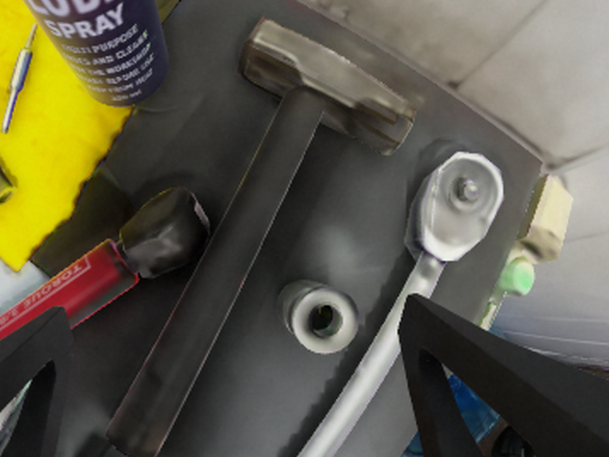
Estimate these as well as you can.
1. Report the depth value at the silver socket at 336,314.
It's 215 millimeters away.
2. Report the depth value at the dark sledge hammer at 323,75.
It's 226 millimeters away.
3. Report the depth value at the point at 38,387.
It's 92 millimeters away.
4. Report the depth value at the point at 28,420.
It's 87 millimeters away.
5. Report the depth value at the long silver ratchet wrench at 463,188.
It's 242 millimeters away.
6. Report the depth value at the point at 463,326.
It's 93 millimeters away.
